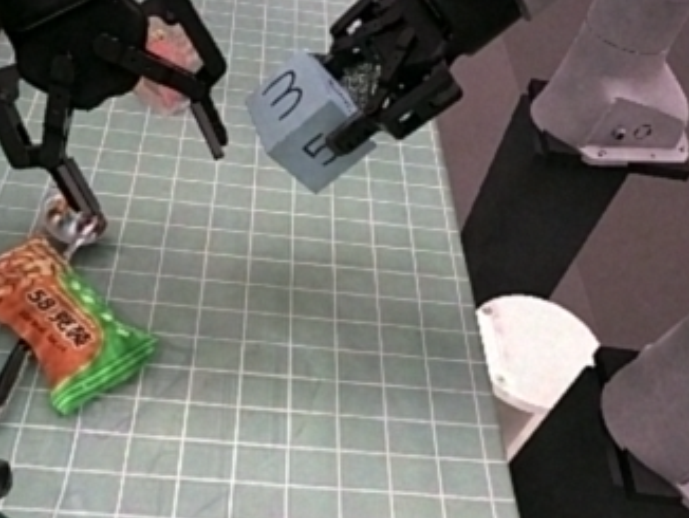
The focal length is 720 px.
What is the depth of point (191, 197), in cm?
84.3
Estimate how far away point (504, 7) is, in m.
0.509
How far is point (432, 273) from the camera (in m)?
0.819
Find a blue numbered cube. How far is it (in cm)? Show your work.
Pixel: (301, 100)
Endpoints: (268, 79), (347, 168)
Size in pixels = sqrt((347 - 268)^2 + (168 - 79)^2) = 119 px
Physical size: about 9.5 cm
Depth = focal length * physical size / size in pixels = 720 * 9.5 / 119 = 57.5 cm
